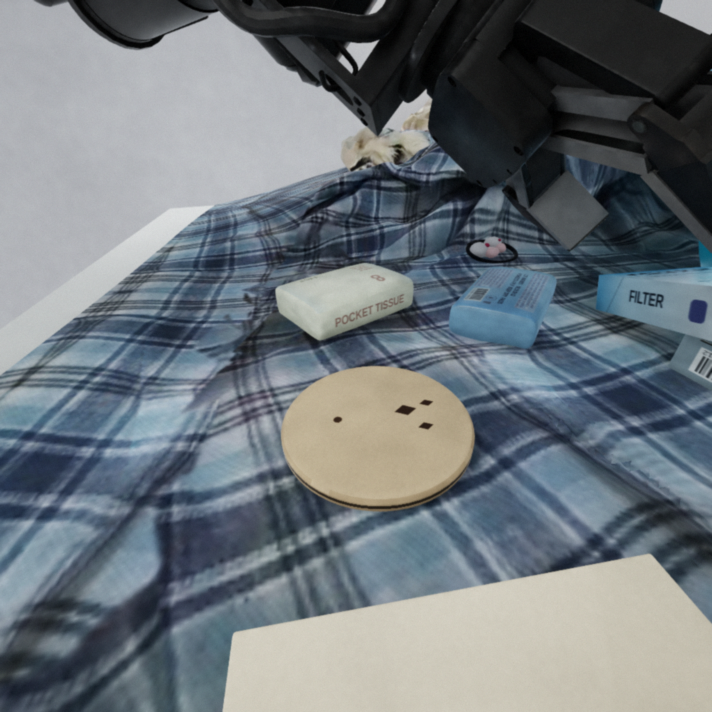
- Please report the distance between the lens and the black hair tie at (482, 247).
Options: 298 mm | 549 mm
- 298 mm
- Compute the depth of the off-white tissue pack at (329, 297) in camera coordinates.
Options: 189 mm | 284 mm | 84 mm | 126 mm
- 189 mm
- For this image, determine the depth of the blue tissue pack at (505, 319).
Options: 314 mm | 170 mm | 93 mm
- 170 mm
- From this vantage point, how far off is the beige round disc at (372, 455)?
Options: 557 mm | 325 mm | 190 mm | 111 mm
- 111 mm
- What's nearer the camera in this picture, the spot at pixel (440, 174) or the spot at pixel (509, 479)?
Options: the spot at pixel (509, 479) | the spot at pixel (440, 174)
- the spot at pixel (509, 479)
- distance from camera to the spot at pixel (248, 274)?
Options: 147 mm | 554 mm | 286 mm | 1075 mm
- 286 mm
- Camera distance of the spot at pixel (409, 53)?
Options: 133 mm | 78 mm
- 133 mm
